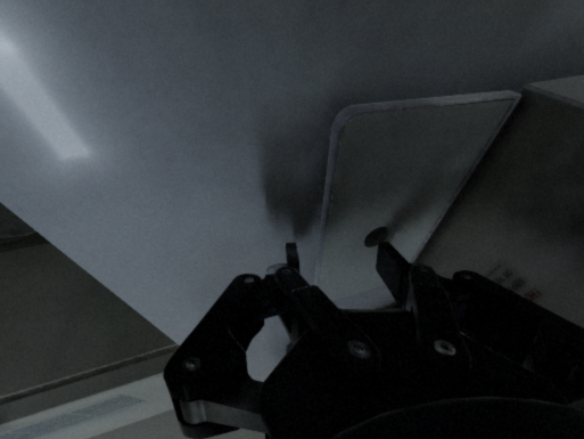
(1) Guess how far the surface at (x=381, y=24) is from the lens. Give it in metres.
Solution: 0.102 metres
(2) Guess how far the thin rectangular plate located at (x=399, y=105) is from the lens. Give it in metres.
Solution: 0.104 metres
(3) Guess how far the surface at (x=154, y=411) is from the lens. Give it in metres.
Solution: 0.841 metres
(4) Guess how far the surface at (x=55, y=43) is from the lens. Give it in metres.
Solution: 0.077 metres
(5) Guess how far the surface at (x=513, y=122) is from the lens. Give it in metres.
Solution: 0.125 metres
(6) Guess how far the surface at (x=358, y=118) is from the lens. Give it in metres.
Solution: 0.100 metres
